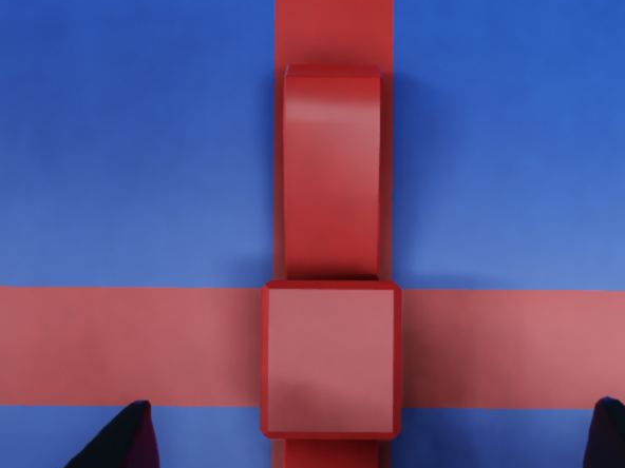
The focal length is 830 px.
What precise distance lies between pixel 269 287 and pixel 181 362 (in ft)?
0.08

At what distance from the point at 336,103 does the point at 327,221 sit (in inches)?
0.57

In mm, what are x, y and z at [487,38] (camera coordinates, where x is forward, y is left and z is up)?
(113, -24, 26)

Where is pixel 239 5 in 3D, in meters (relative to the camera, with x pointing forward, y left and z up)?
(0.114, 0.010, 0.031)

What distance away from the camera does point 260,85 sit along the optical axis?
0.11 m

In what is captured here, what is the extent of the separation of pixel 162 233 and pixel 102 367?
0.065 ft

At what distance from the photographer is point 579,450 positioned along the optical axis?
109 mm

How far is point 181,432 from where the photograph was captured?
0.364 feet

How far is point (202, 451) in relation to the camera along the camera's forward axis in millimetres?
111

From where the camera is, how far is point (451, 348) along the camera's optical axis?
0.11 metres

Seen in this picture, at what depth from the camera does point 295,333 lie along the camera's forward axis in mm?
93

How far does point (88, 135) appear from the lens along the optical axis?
0.374 feet

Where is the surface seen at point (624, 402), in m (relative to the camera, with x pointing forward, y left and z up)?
(0.110, -0.042, -0.023)

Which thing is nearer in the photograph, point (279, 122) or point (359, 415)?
point (359, 415)

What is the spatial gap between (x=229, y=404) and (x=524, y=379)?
0.04 metres

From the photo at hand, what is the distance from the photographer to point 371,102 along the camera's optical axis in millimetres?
101

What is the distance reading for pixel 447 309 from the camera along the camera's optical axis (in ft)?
0.36

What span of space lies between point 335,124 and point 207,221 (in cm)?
2.4

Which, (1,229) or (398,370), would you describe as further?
(1,229)

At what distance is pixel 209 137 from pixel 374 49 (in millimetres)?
25
